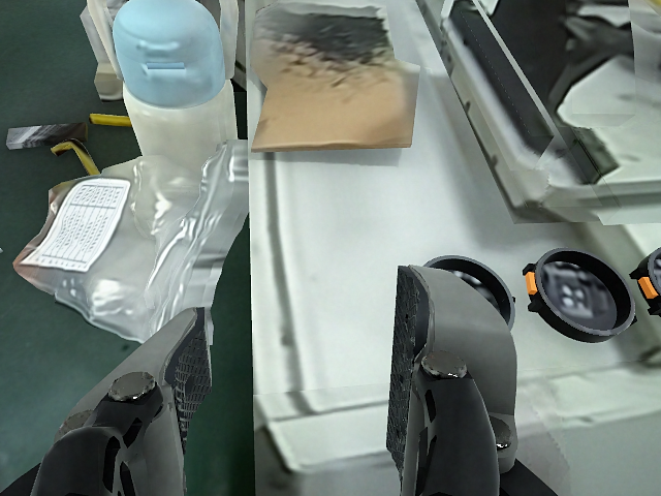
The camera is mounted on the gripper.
The blue capped flask at (213,117) — depth? I need it in centimetres. Digits only. -> 31.6
So how far away from us is the watch housing at (557,279) in this picture? I need it in centimetres. Digits only. -> 21.8
Which is closest to the camera between point (605,66) and the stained cardboard scrap at (334,79)? -> point (605,66)
closer to camera: point (495,342) or the labelled plastic bag at (149,233)? -> point (495,342)
Tell me the distance from the camera to point (570,72). I need it in centimetres. Digits only. -> 20.6
When you look at this photo, can you tell me which of the two, point (658,231) or point (192,185), is positioned farther away from the camera that took it? -> point (192,185)
How far is point (119,407) from me, looking through this camera? I need it in centimetres. Digits only. -> 7.4
